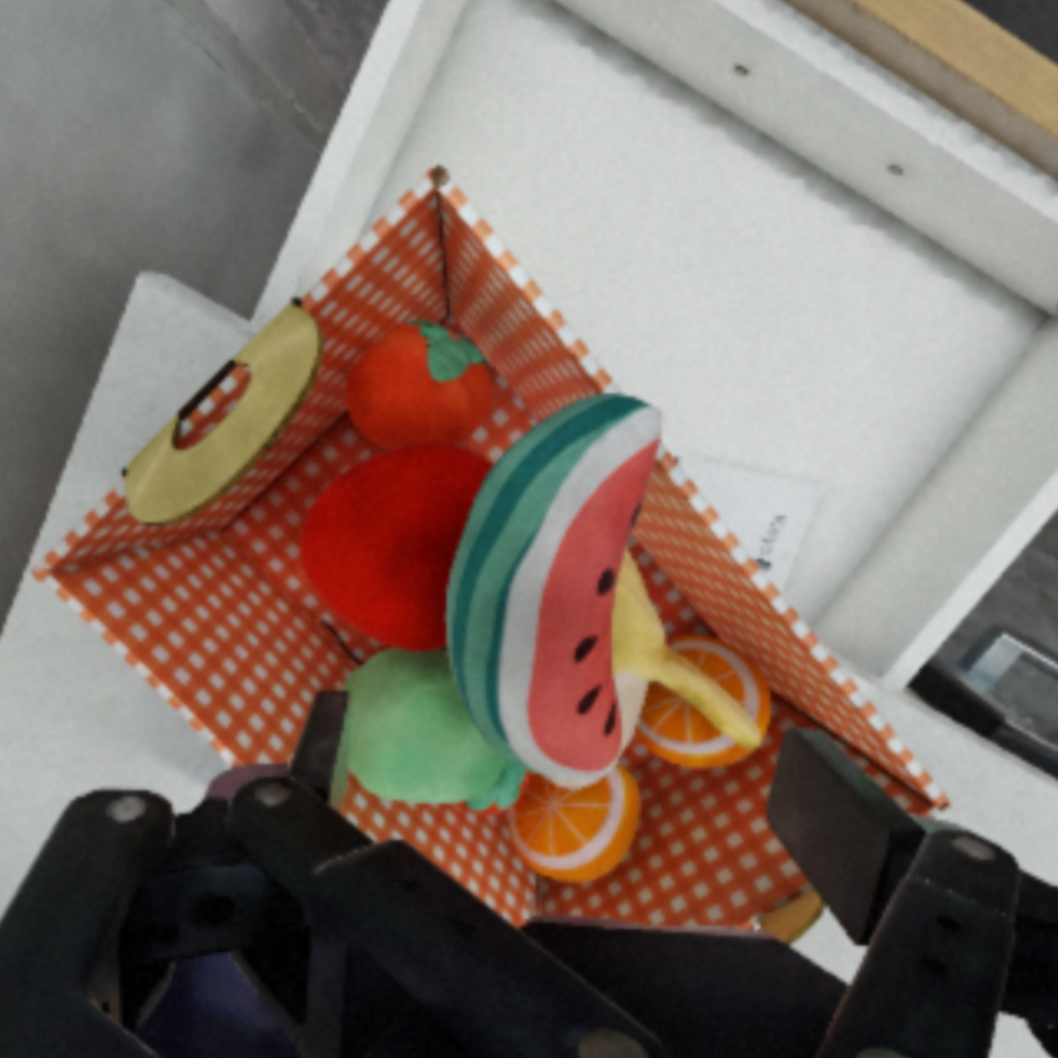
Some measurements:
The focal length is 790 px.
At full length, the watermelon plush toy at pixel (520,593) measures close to 0.112 m.
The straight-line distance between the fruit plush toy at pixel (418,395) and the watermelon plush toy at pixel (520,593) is 0.093 m.
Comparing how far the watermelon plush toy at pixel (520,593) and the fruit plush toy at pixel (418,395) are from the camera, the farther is the fruit plush toy.
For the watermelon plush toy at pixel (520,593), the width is 0.047 m.
